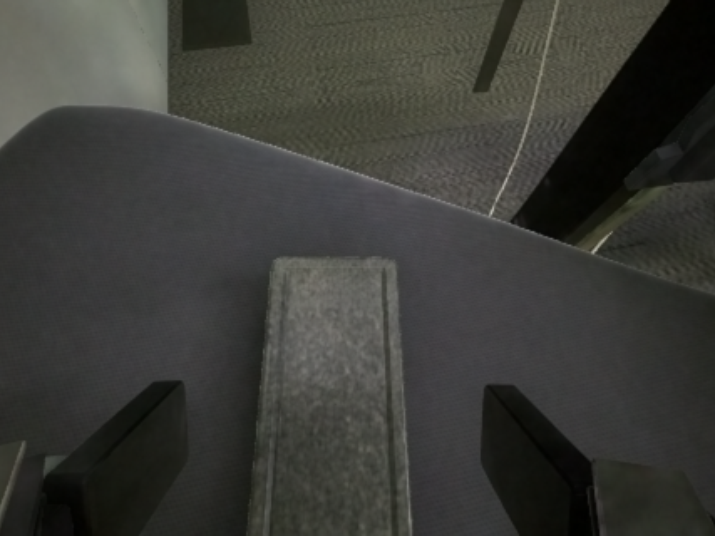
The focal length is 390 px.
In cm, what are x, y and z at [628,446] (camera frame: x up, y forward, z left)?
(-6.9, 15.2, -10.5)

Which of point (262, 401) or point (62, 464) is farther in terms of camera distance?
point (262, 401)

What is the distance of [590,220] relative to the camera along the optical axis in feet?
1.463

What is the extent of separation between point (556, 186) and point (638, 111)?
0.136 meters

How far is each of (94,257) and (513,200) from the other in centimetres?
111.8

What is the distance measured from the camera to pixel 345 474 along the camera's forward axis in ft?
0.390

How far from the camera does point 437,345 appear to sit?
0.169 meters

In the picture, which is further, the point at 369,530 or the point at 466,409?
the point at 466,409

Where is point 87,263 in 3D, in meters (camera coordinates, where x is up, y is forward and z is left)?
(0.002, 0.169, 0.121)

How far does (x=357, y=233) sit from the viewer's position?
192 millimetres

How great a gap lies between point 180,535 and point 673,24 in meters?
0.458

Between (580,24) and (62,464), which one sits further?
(580,24)

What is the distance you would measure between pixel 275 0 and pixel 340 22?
0.283m

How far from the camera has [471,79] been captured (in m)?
1.323

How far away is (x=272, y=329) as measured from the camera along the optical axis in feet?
0.446

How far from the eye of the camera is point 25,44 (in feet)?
1.889

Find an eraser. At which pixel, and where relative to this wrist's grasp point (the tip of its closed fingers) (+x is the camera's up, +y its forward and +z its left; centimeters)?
(318, 349), offset (0.8, 3.2, 0.8)

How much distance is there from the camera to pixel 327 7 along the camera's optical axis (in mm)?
1468
